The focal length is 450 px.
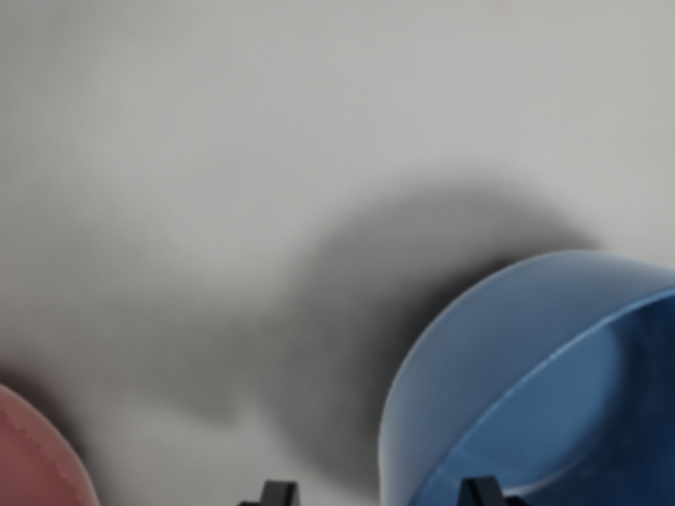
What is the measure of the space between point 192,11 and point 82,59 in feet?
0.114

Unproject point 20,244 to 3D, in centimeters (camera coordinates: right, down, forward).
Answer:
(-9.8, -0.3, 11.6)

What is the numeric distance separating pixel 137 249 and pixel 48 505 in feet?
0.382

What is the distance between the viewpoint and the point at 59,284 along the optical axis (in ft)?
0.392

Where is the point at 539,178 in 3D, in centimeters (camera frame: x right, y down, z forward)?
(5.7, -2.1, 11.8)

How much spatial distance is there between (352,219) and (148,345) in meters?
0.070

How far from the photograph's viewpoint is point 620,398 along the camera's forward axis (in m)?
0.130

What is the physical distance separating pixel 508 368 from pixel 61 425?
0.145m

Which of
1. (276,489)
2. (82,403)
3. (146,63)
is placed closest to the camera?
(276,489)

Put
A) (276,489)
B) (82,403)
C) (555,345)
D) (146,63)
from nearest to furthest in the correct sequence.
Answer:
(555,345), (276,489), (146,63), (82,403)

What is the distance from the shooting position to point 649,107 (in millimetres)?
114

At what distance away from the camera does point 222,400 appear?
129 mm

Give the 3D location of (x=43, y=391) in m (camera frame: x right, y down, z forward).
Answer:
(-0.101, 0.047, 0.127)

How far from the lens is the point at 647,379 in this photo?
12.6cm

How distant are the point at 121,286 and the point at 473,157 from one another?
105mm

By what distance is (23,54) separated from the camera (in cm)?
10.4

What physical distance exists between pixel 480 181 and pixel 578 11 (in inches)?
2.46

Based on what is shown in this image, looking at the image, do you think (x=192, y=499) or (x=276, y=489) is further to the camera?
(x=192, y=499)

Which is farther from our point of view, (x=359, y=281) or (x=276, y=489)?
(x=359, y=281)

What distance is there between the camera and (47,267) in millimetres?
118

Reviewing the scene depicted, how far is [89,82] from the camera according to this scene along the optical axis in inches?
4.23

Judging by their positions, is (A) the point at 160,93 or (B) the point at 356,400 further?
(B) the point at 356,400

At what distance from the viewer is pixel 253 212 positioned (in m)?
0.117
